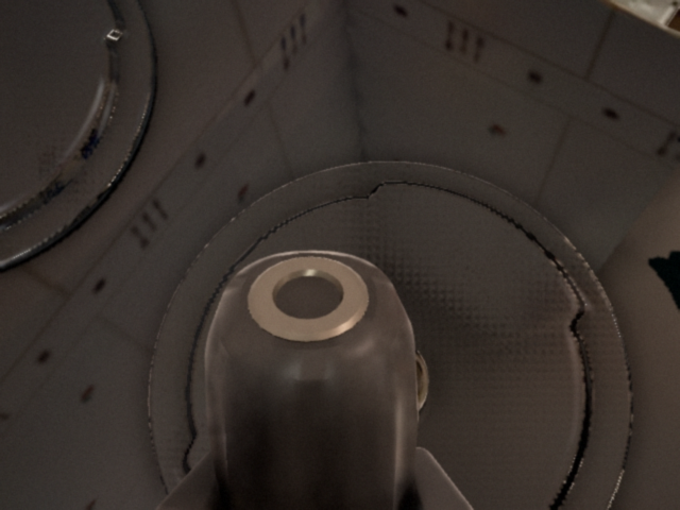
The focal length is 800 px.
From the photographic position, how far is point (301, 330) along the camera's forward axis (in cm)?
8.3

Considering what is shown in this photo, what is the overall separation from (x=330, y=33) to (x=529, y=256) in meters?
0.12

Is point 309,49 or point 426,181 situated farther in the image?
point 309,49

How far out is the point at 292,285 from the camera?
0.09 meters

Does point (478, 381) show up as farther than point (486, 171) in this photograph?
No

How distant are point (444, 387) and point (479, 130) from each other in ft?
0.33

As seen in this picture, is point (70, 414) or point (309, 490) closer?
point (309, 490)

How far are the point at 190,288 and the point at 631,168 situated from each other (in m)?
0.17

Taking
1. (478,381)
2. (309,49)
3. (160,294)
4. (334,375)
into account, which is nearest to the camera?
(334,375)

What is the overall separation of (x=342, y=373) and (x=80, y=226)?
0.24 m

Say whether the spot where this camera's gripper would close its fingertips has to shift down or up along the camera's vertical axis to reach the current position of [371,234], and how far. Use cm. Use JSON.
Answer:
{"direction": "up", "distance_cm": 4.1}

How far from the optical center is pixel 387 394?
0.278ft

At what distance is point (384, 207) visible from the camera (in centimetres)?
28.9

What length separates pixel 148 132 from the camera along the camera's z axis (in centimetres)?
31.5

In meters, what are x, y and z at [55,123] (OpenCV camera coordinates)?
(-0.110, -0.051, 0.310)

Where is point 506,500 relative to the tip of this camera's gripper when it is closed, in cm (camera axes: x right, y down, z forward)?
(5.6, 4.4, 13.3)

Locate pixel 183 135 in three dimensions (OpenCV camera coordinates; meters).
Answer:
(-0.061, -0.047, 0.313)

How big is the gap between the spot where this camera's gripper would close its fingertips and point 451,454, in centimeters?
14.7

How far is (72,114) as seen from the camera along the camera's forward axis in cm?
31.1

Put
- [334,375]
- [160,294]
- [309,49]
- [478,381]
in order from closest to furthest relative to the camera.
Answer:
[334,375] → [478,381] → [160,294] → [309,49]

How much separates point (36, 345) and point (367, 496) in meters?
0.23

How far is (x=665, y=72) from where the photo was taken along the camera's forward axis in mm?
306

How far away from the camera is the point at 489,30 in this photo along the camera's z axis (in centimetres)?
31.8

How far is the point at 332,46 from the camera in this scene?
0.32 meters

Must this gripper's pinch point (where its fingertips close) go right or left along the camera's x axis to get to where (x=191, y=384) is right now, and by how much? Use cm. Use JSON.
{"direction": "left", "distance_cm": 4.8}

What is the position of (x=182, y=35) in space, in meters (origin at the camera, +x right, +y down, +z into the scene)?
(-0.065, -0.090, 0.328)

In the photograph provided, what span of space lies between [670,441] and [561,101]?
0.425ft
